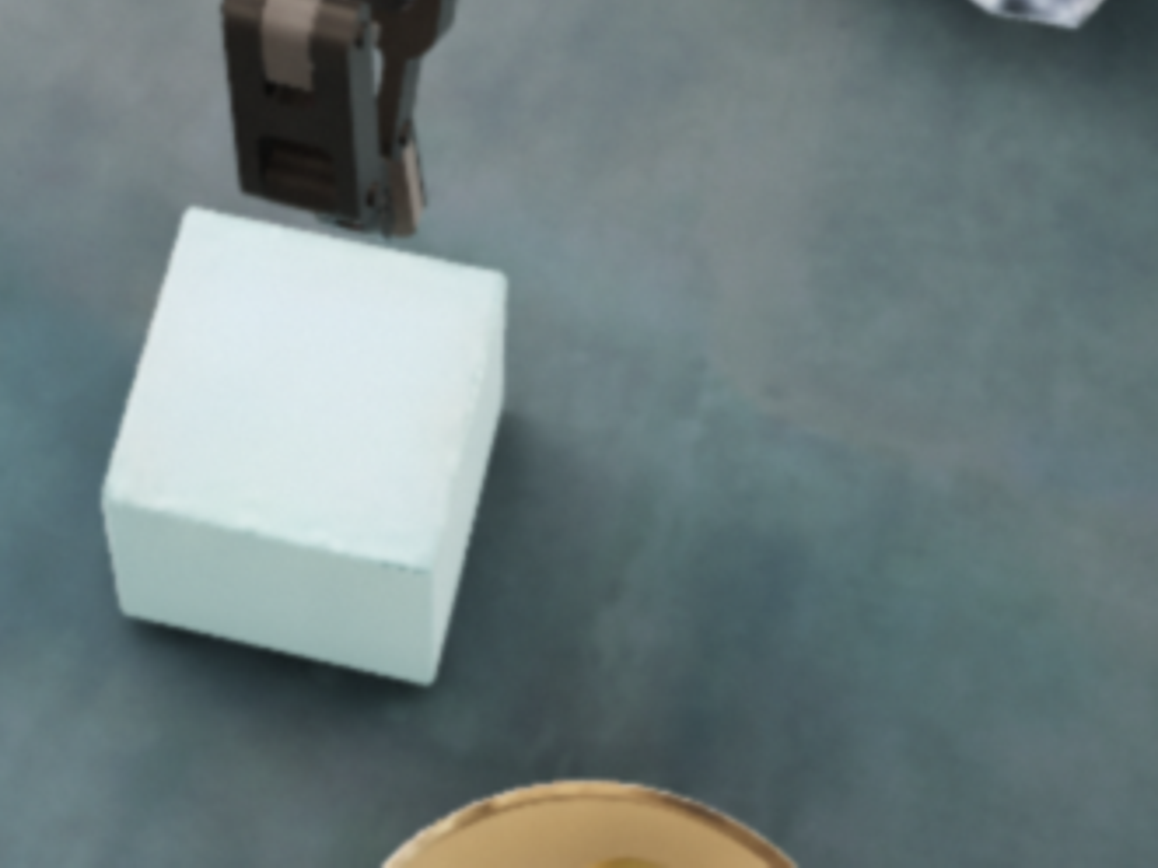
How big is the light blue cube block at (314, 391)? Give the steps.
True size ≈ 9.3 cm
Edges: (256, 643), (349, 241)
Apparent size = √((349 - 256)² + (643 - 241)²) = 413 px
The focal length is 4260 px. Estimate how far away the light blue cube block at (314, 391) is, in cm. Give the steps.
Distance from the camera = focal length · true size / apparent size = 4260 · 9.3 / 413 = 95.9 cm
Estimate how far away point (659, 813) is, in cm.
87.1
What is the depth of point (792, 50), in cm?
100.8
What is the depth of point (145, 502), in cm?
88.9
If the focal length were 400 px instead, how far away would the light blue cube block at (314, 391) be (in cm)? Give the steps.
Distance from the camera = focal length · true size / apparent size = 400 · 9.3 / 413 = 9.0 cm
